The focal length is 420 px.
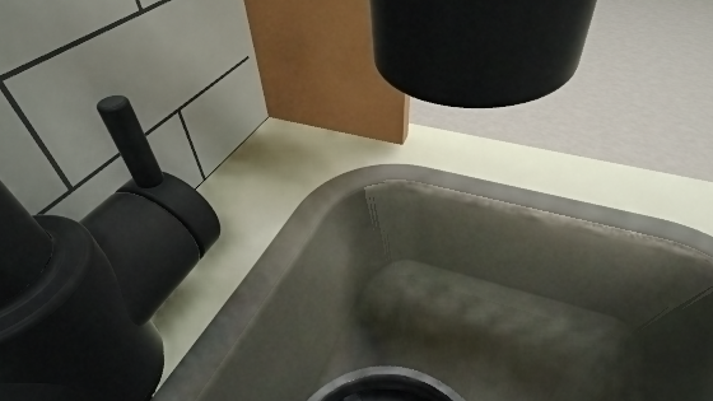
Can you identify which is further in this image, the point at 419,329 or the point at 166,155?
the point at 419,329

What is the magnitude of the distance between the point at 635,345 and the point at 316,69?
193mm

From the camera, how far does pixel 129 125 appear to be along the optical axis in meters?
0.11

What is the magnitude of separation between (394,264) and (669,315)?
12.2 cm

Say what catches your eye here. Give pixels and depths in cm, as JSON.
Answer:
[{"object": "tap lever", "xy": [145, 161], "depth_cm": 11.9}]

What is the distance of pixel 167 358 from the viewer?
0.436 feet

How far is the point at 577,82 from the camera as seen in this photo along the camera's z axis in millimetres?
1596

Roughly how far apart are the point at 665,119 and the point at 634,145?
0.23m

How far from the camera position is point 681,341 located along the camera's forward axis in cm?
16.3

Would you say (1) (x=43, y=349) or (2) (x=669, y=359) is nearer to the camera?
(1) (x=43, y=349)

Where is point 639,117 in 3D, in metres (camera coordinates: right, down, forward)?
(0.976, -0.285, 1.405)

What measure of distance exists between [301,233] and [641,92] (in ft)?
5.88

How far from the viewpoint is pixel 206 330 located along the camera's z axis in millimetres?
135

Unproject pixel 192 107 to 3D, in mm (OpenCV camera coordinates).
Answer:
(-66, -38, 176)

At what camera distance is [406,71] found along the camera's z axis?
46 mm

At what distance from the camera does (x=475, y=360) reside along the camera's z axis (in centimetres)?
19.6

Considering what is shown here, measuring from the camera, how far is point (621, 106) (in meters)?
1.46

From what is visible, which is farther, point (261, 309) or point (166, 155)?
point (166, 155)
